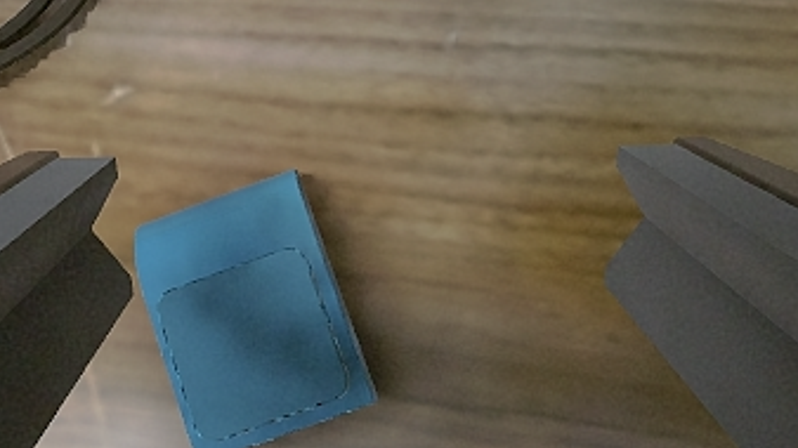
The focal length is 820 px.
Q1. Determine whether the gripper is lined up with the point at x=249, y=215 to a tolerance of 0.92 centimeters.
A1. no

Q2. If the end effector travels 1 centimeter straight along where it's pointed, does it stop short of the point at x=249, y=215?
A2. yes

